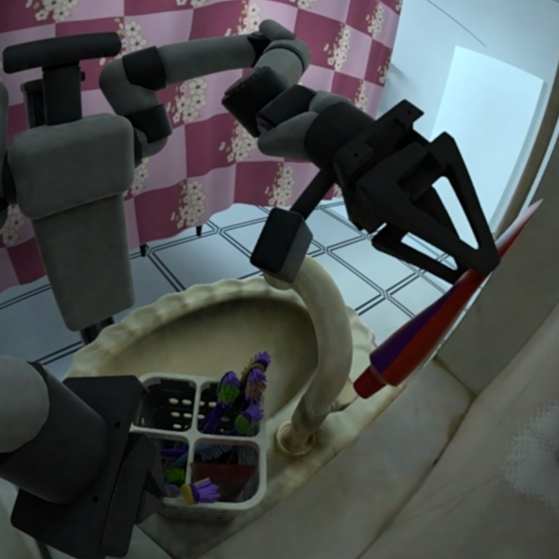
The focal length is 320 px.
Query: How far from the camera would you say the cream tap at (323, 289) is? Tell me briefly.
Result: The camera is 25.3 cm from the cream tap at (323, 289).
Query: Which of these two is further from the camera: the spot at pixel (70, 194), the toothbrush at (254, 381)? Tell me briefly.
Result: The spot at pixel (70, 194), I'd say.
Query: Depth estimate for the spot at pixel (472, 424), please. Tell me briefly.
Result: About 33.0 cm.
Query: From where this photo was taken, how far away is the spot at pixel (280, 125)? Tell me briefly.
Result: It's about 23.5 cm away.
